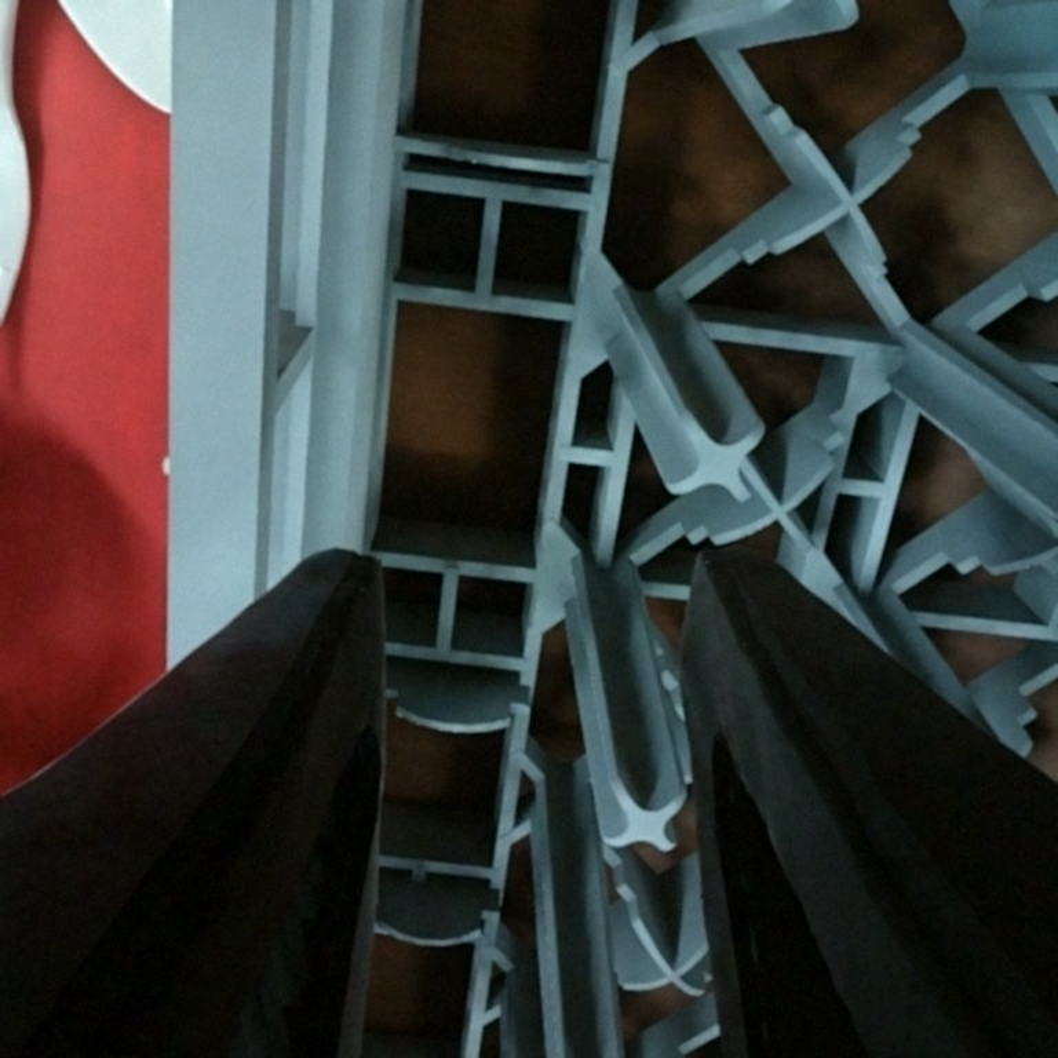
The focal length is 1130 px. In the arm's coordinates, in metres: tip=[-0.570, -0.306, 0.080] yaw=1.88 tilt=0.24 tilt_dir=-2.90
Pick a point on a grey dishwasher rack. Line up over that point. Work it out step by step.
Grey dishwasher rack: at (313, 95)
Going straight down, the gripper lands at: (518, 273)
Gap right in the image ≈ -0.027 m
Gap up in the image ≈ 0.034 m
Image right, in the arm's axes = (cos(yaw), sin(yaw)) = (cos(1.88), sin(1.88)) = (-0.304, 0.953)
Image up, in the arm's axes = (-sin(yaw), cos(yaw)) = (-0.953, -0.304)
Move = gap right · image right + gap up · image up = -0.027 · (-0.304, 0.953) + 0.034 · (-0.953, -0.304) = (-0.024, -0.036) m
New position = tip + move = (-0.570, -0.306) + (-0.024, -0.036) = (-0.594, -0.342) m
Distance to move = √((-0.024)² + (-0.036)²) = 0.043 m
Lined up before moving (within 0.02 m)? 0.043 ≥ 0.02, so no
